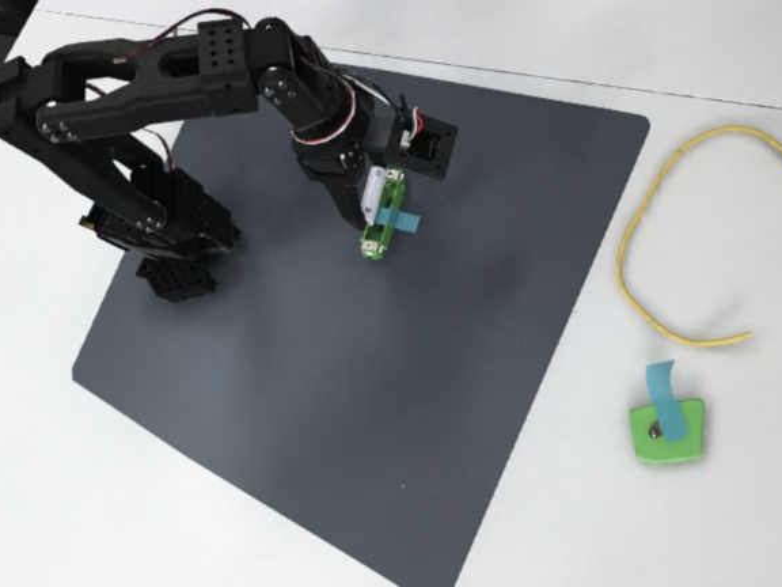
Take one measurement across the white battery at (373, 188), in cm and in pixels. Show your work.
Physical size ≈ 4.8 cm
Endpoints: (365, 219), (379, 167)
Size in pixels = sqrt((379 - 365)^2 + (219 - 167)^2) = 54 px
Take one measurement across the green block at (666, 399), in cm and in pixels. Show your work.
Physical size ≈ 6.9 cm
Endpoints: (666, 361), (666, 461)
Size in pixels = 461 - 361 = 100 px
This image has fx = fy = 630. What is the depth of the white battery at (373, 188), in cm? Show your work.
Depth = focal length * physical size / size in pixels = 630 * 4.8 / 54 = 56.0 cm
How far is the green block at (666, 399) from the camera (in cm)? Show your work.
Depth = focal length * physical size / size in pixels = 630 * 6.9 / 100 = 43.5 cm
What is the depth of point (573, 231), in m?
0.506
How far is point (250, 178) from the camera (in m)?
0.638
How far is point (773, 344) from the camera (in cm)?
43.4
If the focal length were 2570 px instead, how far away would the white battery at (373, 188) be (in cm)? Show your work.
Depth = focal length * physical size / size in pixels = 2570 * 4.8 / 54 = 228.4 cm
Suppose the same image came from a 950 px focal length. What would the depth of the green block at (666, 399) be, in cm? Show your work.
Depth = focal length * physical size / size in pixels = 950 * 6.9 / 100 = 65.5 cm
